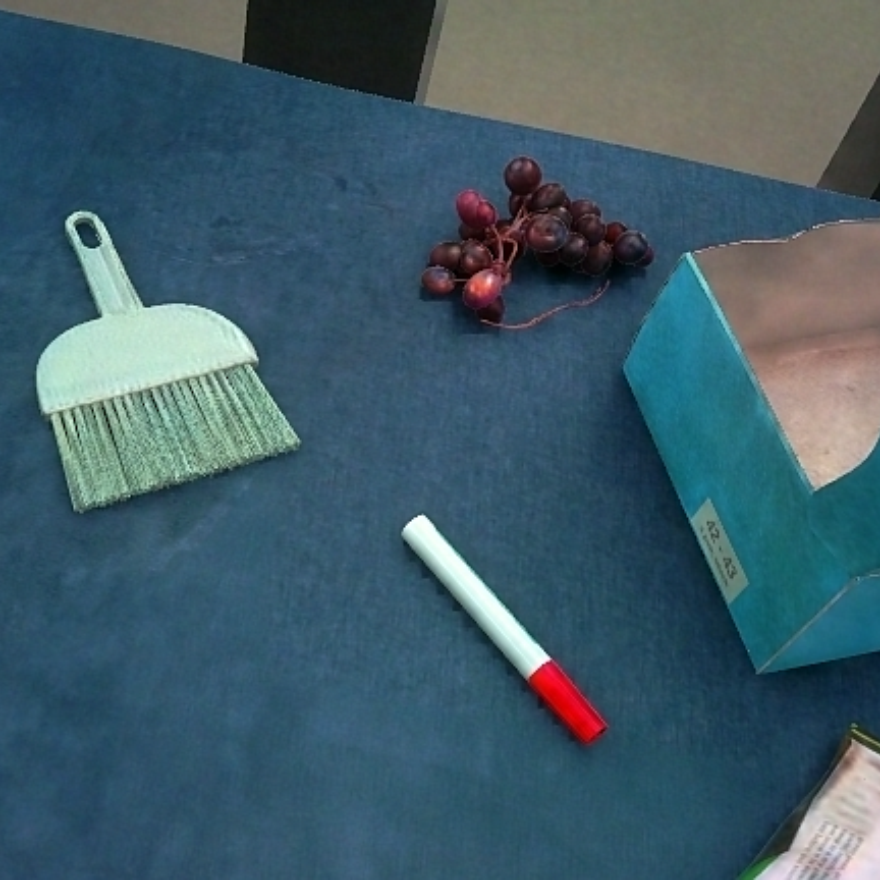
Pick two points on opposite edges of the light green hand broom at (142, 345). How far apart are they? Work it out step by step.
Physical span ≈ 10.8 cm
Opposite edges: (36, 382), (225, 317)
Span in the image = √((225 − 36)² + (382 − 317)²) = 200 px
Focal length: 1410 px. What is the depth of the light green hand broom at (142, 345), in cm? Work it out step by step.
Distance from the camera = focal length × physical span ÷ span in the image = 1410 × 10.8 ÷ 200 = 76.1 cm
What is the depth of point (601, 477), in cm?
76.6
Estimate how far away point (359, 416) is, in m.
0.76
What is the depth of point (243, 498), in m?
0.72
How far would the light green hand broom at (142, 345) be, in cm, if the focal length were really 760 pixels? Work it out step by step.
Distance from the camera = focal length × physical span ÷ span in the image = 760 × 10.8 ÷ 200 = 41.0 cm
